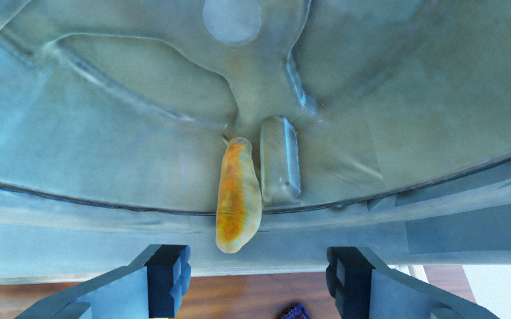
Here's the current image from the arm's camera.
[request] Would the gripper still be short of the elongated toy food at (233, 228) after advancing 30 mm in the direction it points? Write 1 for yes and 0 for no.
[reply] 1
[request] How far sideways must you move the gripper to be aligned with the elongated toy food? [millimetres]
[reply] Left: 16 mm.
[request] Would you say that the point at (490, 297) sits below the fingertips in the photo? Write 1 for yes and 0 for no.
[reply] 1.
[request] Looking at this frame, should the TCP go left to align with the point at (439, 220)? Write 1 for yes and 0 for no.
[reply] 0
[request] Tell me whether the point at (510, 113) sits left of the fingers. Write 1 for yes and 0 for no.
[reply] 0
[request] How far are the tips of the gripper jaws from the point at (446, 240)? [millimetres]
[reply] 110 mm.
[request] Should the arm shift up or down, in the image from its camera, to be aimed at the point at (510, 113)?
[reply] Up.
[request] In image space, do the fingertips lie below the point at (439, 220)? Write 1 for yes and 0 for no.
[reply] 1.
